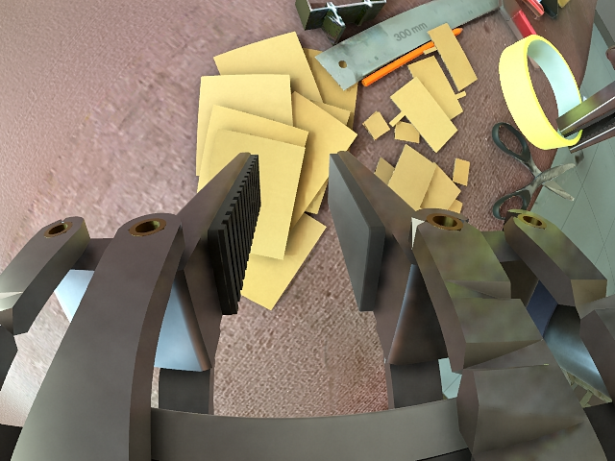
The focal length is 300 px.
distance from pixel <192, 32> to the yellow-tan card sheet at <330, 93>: 0.137 m.
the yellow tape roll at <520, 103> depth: 0.149 m.
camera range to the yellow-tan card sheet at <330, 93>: 0.236 m.
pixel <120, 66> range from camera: 0.208 m.
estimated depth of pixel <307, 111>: 0.228 m.
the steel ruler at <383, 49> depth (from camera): 0.234 m.
